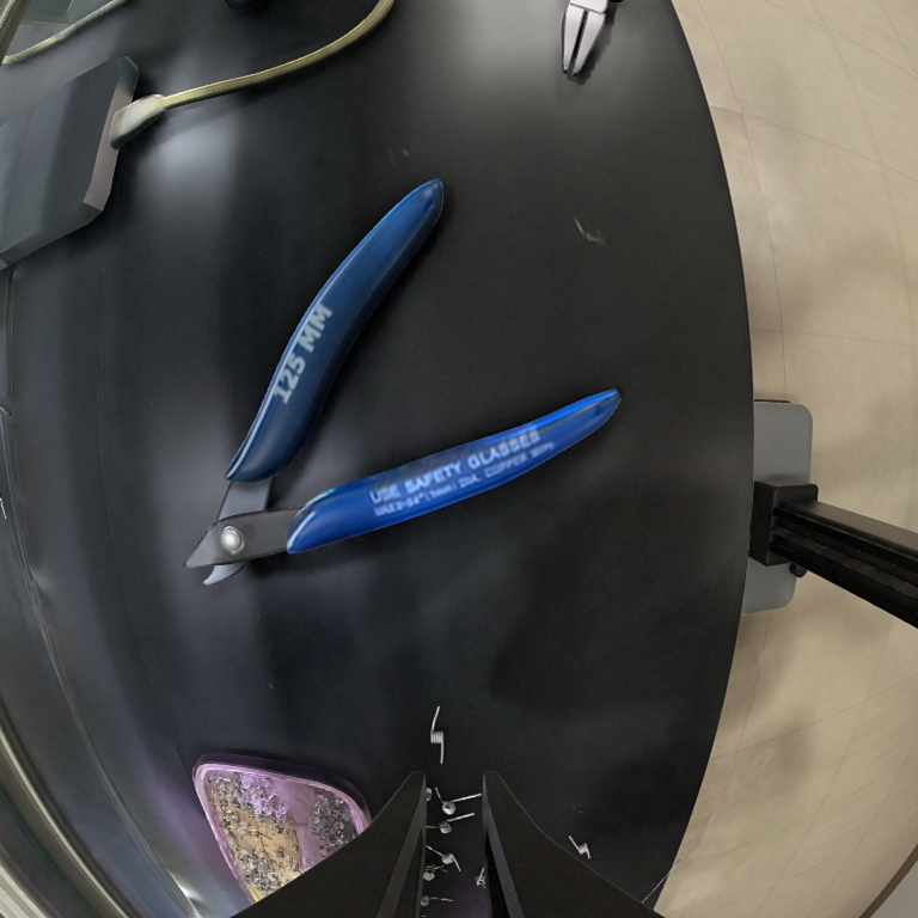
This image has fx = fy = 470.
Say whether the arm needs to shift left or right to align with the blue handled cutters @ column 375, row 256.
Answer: left
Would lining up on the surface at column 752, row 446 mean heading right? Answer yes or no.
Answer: yes
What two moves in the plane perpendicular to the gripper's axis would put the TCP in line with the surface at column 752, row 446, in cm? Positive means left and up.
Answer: [-9.1, 8.2]
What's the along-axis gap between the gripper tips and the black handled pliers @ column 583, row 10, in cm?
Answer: 2.1
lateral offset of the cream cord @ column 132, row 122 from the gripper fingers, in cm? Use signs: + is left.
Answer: 10.8
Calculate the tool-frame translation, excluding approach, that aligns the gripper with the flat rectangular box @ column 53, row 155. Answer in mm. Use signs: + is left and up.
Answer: [145, 189]
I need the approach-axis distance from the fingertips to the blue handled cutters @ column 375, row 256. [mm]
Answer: 24
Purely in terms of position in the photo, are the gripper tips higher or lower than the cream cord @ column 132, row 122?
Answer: lower
